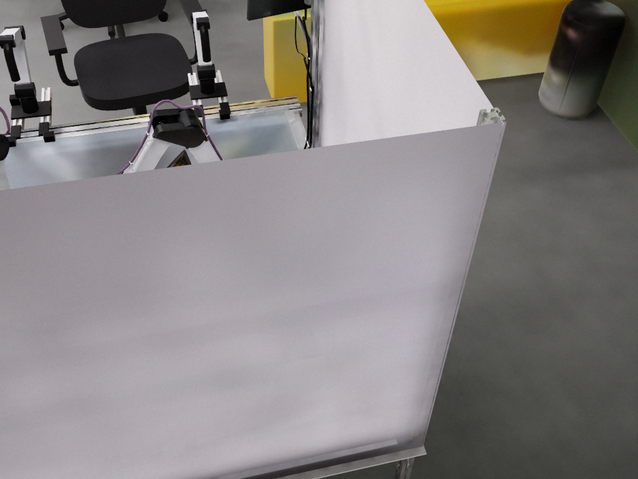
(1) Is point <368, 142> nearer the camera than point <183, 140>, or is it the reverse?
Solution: point <368, 142>
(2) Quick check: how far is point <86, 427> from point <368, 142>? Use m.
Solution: 0.80
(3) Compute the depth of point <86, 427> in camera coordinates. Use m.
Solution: 1.44
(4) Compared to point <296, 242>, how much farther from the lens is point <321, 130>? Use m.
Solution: 1.18
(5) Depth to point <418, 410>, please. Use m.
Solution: 1.71
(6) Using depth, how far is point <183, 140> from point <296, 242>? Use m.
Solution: 0.83
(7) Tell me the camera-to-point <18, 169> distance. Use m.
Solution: 2.38
